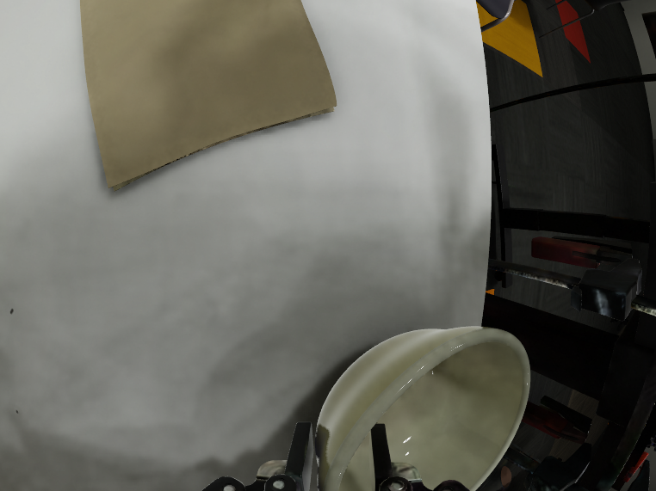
Depth-wise, the point at (x=387, y=32) exceeds the brown paper located at (x=240, y=53) by 3.2 centimetres.
The estimated distance from the point at (x=387, y=32) to the brown paper located at (x=240, y=53) is 8.8 centimetres.
The point at (x=497, y=385) is at a depth of 15.1 centimetres.
Comparing how far the point at (x=281, y=149) and the point at (x=380, y=235) are from the camera, the farther is the point at (x=380, y=235).
Relative to the point at (x=108, y=419), the point at (x=419, y=202) is further back by 5.9 centimetres.
From where the picture was taken, the point at (x=208, y=224) is about 12.6 centimetres away.
